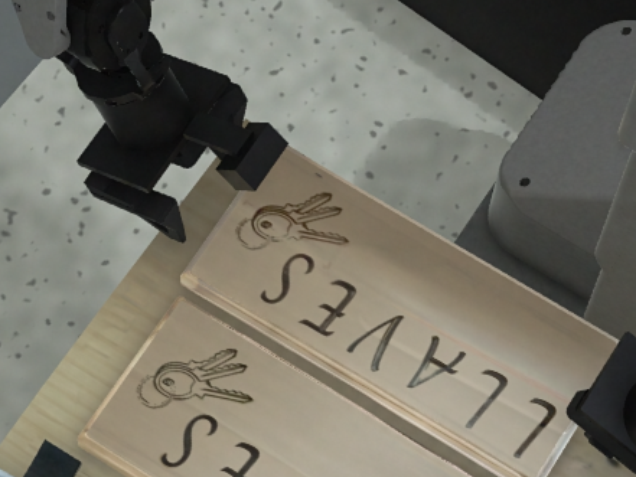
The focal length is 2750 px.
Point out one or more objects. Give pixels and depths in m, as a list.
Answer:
- wooden sign (452,329): 1.950 m

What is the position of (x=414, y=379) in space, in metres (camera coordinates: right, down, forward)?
(0.068, 0.099, 1.935)

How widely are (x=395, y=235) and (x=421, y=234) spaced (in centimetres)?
1.9

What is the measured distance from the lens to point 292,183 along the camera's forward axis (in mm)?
1987

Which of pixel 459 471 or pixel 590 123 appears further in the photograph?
pixel 590 123

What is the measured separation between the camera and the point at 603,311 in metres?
2.11

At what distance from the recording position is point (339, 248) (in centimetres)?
197.0

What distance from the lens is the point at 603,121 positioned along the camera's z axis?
248.2 cm

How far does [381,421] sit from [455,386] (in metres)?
0.06

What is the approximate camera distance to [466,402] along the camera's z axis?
1930 mm

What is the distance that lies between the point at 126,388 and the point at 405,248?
225 millimetres

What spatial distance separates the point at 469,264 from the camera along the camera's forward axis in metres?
1.97

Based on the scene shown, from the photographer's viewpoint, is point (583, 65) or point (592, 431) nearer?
point (592, 431)

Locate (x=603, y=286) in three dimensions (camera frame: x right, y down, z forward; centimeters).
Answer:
(21.4, 3.6, 207.0)

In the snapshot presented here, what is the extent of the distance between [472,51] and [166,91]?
1107 mm

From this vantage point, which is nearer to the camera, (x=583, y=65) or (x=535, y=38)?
(x=583, y=65)

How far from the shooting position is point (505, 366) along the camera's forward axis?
1941mm

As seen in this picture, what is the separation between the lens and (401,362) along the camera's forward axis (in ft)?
6.36
